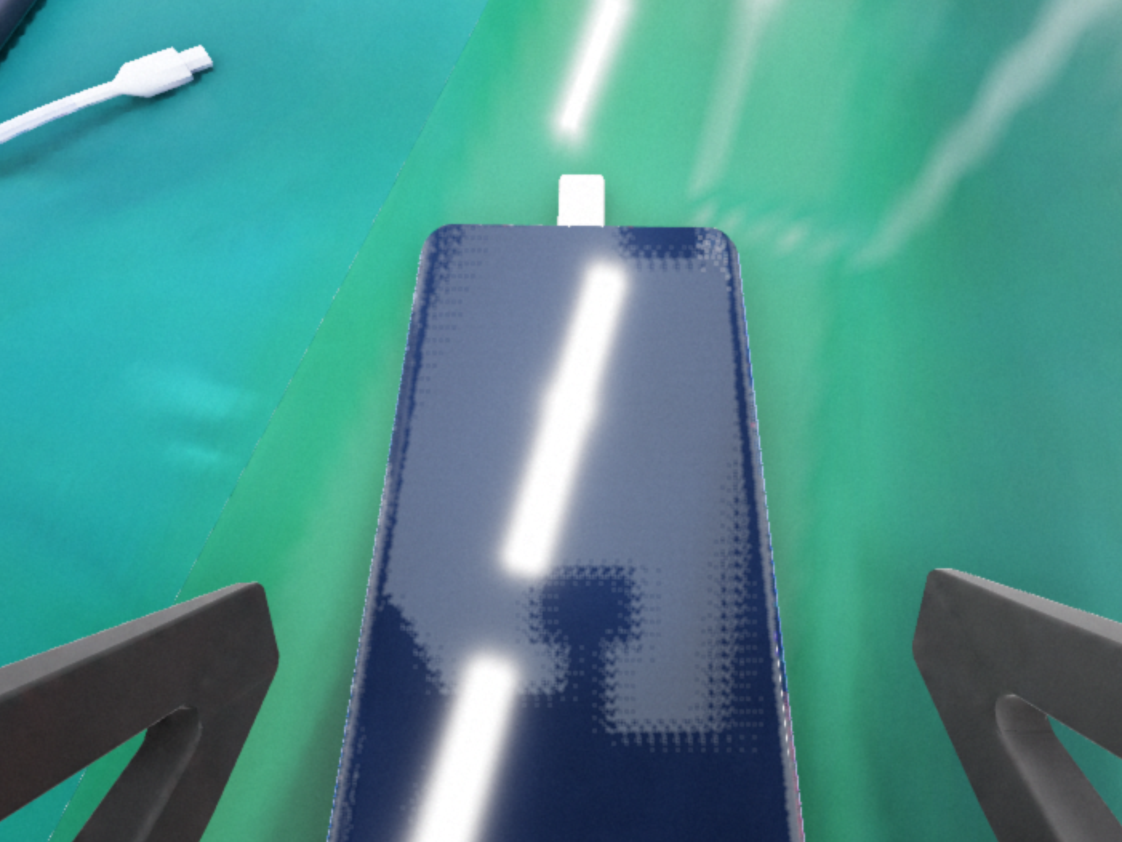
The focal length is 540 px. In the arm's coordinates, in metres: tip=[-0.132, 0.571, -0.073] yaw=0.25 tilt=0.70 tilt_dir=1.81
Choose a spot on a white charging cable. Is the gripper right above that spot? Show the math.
White charging cable: at (151, 77)
Spot straight below the gripper: (590, 616)
Offset right in the image ≈ -0.119 m
Offset up in the image ≈ 0.136 m
Image right, in the arm's axes = (cos(yaw), sin(yaw)) = (cos(0.25), sin(0.25)) = (0.969, 0.247)
Image up, in the arm's axes = (-sin(yaw), cos(yaw)) = (-0.247, 0.969)
Move = offset right × image right + offset up × image up = -0.119 × (0.969, 0.247) + 0.136 × (-0.247, 0.969) = (-0.149, 0.102) m
Goal = tip + move = (-0.132, 0.571) + (-0.149, 0.102) = (-0.281, 0.673) m
Distance to move = √((-0.149)² + 0.102²) = 0.181 m
Lined up (within 0.02 m)? 0.181 ≥ 0.02, so no
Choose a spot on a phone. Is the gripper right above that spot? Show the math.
Phone: at (557, 404)
Spot straight below the gripper: (590, 616)
Offset right in the image ≈ -0.006 m
Offset up in the image ≈ 0.040 m
Image right, in the arm's axes = (cos(yaw), sin(yaw)) = (cos(0.25), sin(0.25)) = (0.969, 0.247)
Image up, in the arm's axes = (-sin(yaw), cos(yaw)) = (-0.247, 0.969)
Move = offset right × image right + offset up × image up = -0.006 × (0.969, 0.247) + 0.040 × (-0.247, 0.969) = (-0.016, 0.037) m
Goal = tip + move = (-0.132, 0.571) + (-0.016, 0.037) = (-0.148, 0.608) m
Distance to move = √((-0.016)² + 0.037²) = 0.040 m
Lined up (within 0.02 m)? 0.040 ≥ 0.02, so no
